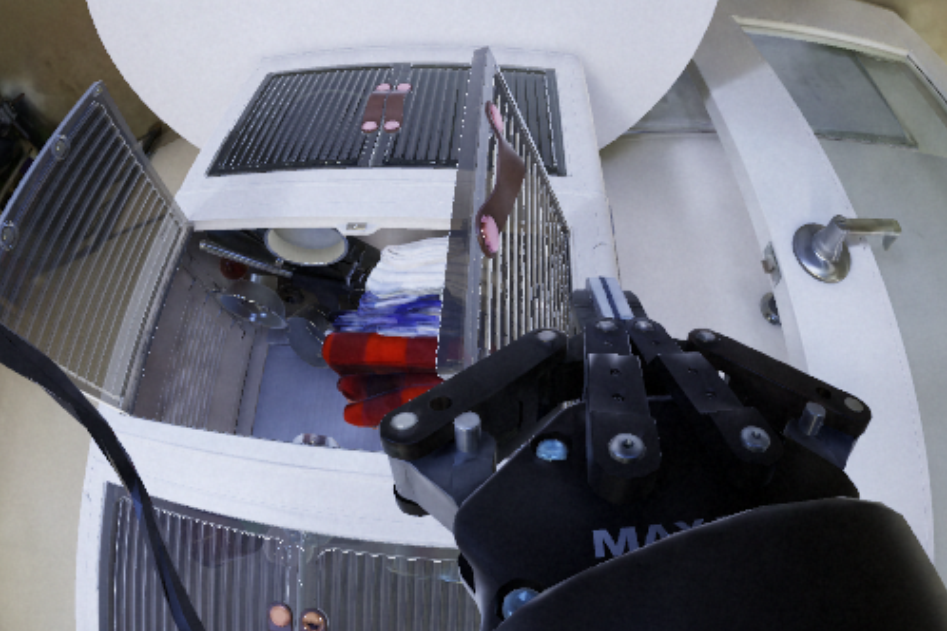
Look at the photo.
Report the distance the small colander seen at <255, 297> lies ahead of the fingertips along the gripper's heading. Approximately 26.6 cm.
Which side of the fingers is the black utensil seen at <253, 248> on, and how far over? 31.3 cm left.
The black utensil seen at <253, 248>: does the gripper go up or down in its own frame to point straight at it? Down.
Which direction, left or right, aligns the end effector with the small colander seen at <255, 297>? Left.
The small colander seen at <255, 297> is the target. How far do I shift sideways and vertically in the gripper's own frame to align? 32.7 cm left and 11.7 cm down.
